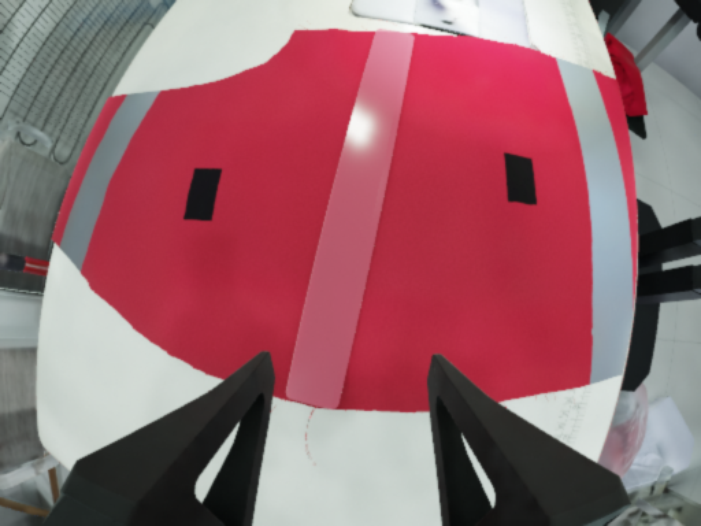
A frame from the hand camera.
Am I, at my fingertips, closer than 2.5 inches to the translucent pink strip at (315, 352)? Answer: No
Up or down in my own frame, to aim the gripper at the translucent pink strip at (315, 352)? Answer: In gripper coordinates, pointing straight at the translucent pink strip at (315, 352) requires the gripper to move down.
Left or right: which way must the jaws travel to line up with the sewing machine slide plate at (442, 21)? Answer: The answer is right.
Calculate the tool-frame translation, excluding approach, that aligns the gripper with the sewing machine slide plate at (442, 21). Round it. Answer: The sideways and vertical offset from the gripper's axis to the sewing machine slide plate at (442, 21) is 3 inches to the right and 7 inches up.
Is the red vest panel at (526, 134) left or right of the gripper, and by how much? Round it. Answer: It comes to 5 inches to the right.
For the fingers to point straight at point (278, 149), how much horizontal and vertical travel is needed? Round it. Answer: Go 2 inches to the left and 2 inches up.
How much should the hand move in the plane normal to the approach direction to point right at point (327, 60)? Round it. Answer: The alignment correction needed for point (327, 60) in the gripper frame is 1 inch to the left and 5 inches up.
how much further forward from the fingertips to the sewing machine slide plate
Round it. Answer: The sewing machine slide plate is 9 inches ahead.
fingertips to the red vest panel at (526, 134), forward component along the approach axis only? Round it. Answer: Roughly 6 inches.
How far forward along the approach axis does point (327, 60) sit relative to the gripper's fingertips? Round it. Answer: Still 8 inches.
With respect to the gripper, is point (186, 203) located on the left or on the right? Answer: I'm going with left.
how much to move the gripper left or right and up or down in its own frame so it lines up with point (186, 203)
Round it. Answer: To center point (186, 203) on the tool axis, the gripper moves 5 inches to the left and 1 inch up.
